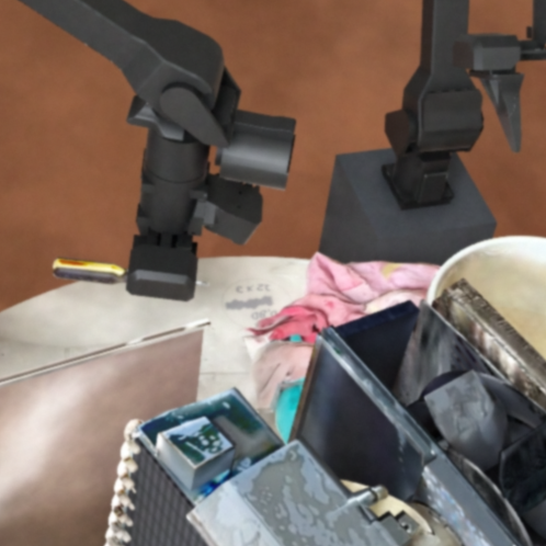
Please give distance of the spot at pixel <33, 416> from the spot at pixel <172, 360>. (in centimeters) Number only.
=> 10.5
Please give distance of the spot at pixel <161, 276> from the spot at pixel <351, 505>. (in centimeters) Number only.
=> 45.7
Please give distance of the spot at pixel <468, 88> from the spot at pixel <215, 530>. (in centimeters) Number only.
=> 77.5
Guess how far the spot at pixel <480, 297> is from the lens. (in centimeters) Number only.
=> 122.9
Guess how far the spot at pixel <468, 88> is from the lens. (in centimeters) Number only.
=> 162.2
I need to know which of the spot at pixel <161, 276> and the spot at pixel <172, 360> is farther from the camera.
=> spot at pixel <161, 276>
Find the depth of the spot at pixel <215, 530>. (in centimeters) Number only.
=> 97.3
